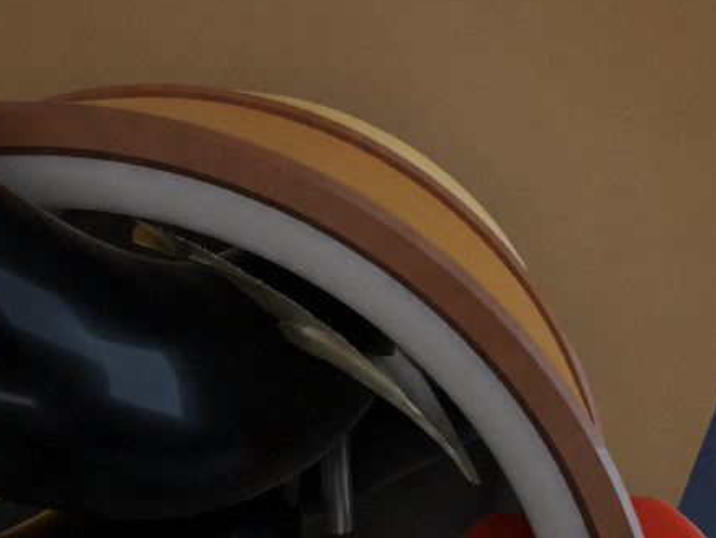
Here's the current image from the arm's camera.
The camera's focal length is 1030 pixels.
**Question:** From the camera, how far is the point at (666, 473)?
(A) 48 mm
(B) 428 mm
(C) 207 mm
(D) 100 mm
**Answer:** C

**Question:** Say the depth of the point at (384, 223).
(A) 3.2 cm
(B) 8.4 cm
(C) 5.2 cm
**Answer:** B

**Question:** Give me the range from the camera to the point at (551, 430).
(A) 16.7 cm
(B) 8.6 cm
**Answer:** B

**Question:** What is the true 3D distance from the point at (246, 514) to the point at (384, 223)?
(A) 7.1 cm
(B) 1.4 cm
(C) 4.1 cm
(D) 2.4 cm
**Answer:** C

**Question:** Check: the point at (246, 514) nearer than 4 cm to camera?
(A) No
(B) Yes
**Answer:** A

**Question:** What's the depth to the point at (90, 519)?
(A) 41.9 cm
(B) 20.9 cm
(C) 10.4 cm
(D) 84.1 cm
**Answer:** C

